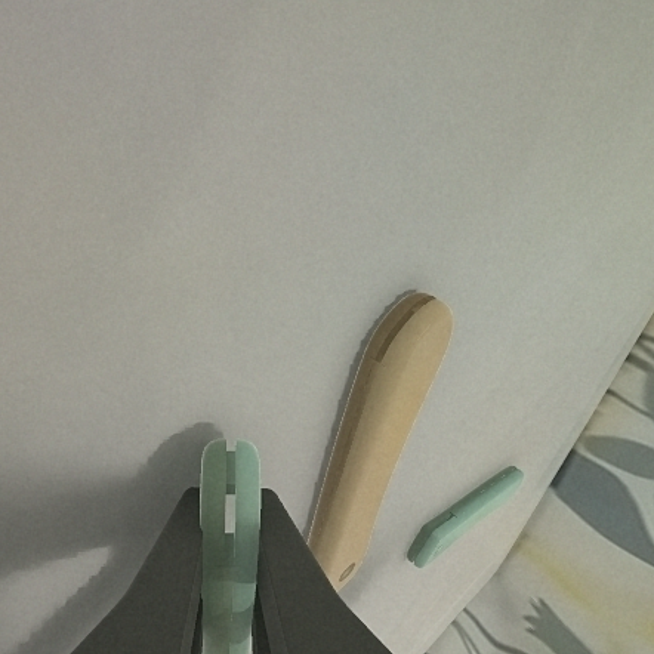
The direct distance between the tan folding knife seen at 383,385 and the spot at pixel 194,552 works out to 5.7 cm.
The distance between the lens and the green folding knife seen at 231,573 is 9.0 cm.
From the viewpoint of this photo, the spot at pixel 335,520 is 15.3 cm away.
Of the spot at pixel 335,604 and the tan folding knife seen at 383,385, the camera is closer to the spot at pixel 335,604.
